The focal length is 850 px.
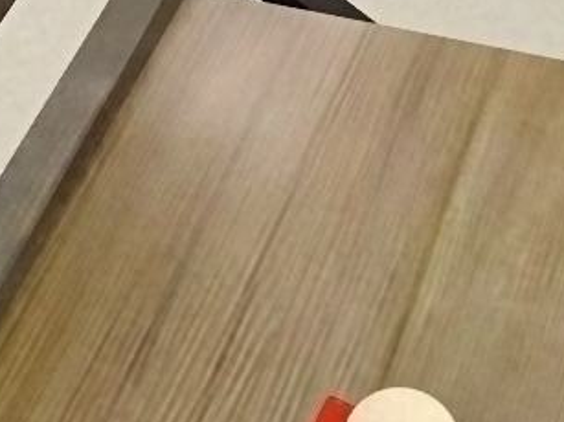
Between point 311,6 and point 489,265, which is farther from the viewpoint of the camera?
point 311,6

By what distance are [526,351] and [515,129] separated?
0.106 meters

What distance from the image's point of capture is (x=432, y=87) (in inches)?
16.38

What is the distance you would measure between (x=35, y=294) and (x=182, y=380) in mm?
88

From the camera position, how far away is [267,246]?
388 mm

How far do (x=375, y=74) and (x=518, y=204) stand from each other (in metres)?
0.098

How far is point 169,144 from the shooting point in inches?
16.77

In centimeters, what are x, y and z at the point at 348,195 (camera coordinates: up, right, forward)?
(0.7, 3.0, 39.4)

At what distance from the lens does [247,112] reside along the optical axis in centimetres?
42.7

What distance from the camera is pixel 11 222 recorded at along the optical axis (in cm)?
41.8

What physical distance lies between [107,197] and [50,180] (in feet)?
0.113

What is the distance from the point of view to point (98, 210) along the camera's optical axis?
1.356 ft

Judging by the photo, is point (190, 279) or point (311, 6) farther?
point (311, 6)

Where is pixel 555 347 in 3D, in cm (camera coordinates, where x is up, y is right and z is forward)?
(-5.4, 10.7, 34.5)

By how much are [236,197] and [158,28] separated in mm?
123

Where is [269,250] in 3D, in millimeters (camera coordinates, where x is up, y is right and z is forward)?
(-18, -6, 387)

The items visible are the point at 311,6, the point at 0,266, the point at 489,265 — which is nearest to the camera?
the point at 489,265

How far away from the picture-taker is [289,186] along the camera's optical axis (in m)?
0.402

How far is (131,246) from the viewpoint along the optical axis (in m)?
0.400

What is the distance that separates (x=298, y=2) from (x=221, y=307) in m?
0.174

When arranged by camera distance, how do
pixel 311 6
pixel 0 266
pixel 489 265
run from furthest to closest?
pixel 311 6
pixel 0 266
pixel 489 265

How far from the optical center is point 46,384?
37.2 centimetres
